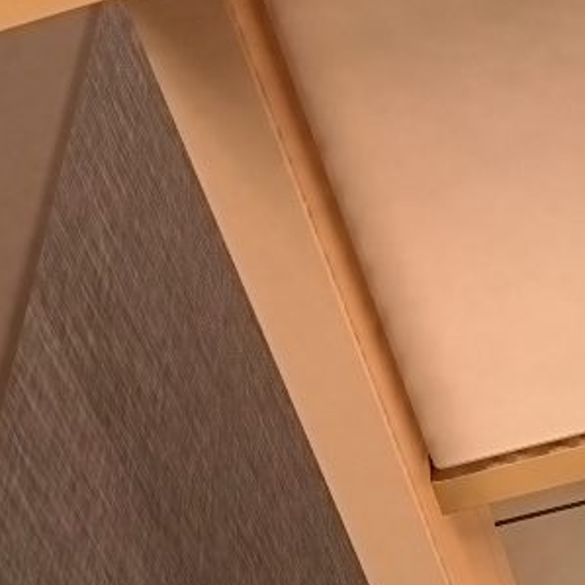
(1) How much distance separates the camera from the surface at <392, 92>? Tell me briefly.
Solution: Looks like 28.7 centimeters.
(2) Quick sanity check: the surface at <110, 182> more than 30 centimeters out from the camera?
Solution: yep
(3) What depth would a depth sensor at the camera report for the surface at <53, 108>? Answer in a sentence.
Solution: It's 60.1 centimeters away.
